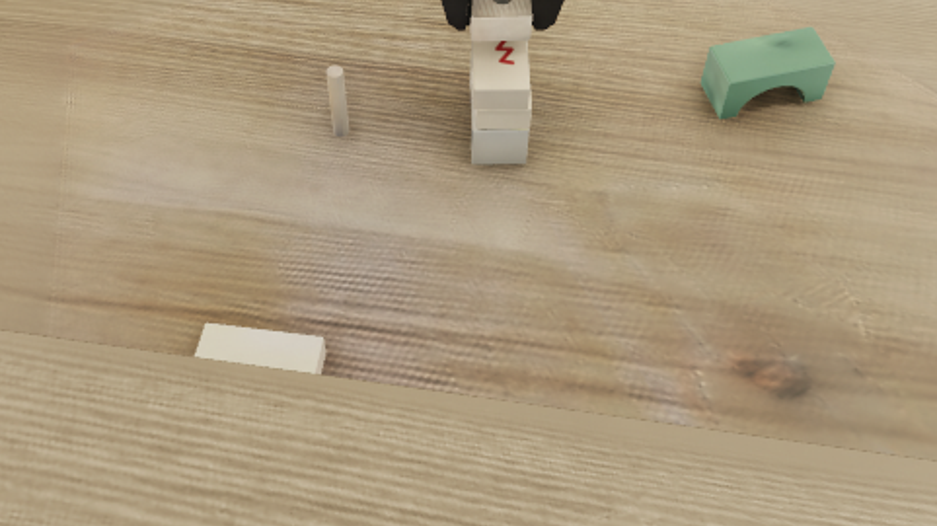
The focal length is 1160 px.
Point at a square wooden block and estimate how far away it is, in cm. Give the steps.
Location: (505, 6)
Edge pixels: (471, 9), (531, 9)
Span in the image = 531 - 471 = 60 px
Real span ≈ 3.0 cm
Distance from the camera = focal length × real span / span in the image = 1160 × 3.0 / 60 = 58.0 cm
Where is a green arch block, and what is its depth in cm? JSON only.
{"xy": [762, 59], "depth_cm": 63.6}
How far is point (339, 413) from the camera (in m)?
0.409
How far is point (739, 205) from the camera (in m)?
0.617
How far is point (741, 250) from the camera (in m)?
0.600
